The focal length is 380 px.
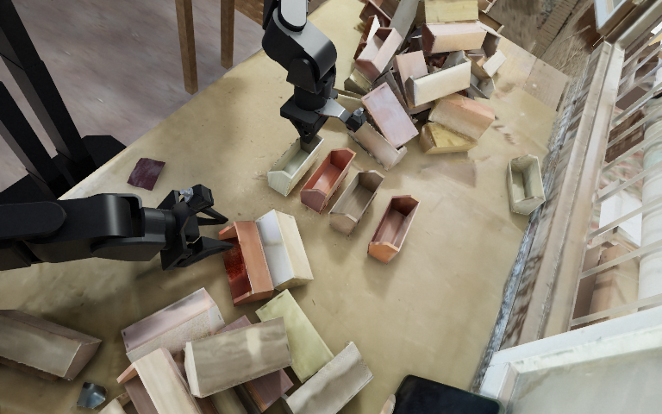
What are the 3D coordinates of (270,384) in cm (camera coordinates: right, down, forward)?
(-8.2, 23.9, 50.7)

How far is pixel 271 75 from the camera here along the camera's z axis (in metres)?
0.86

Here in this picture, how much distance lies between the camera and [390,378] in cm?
59.4

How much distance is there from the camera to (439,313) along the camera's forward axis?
66.8 centimetres

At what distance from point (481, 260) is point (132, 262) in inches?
24.67

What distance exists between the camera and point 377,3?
1043 millimetres

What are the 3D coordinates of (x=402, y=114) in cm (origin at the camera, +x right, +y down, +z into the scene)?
(14.4, -18.5, 75.2)

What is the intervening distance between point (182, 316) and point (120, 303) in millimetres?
110

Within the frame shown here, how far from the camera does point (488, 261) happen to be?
74.5 centimetres

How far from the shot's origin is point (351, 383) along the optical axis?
0.53m

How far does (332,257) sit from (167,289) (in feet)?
0.90

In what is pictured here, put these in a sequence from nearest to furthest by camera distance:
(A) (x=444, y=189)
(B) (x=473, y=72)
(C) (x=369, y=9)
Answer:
1. (A) (x=444, y=189)
2. (B) (x=473, y=72)
3. (C) (x=369, y=9)

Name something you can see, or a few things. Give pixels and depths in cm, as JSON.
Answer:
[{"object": "pale wooden box", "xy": [282, 240], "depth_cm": 60.0}, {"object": "weathered wooden box", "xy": [213, 362], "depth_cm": 44.5}, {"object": "brown upturned box", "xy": [71, 354], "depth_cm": 45.8}, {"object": "red box", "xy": [240, 277], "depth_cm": 61.1}, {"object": "brown wooden box", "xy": [349, 210], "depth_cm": 72.6}]

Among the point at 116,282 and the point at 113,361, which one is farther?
the point at 116,282

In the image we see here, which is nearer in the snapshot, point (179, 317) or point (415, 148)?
point (179, 317)

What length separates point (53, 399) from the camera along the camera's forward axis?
0.48m

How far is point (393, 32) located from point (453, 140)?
11.20 inches

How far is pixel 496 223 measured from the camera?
31.49 inches
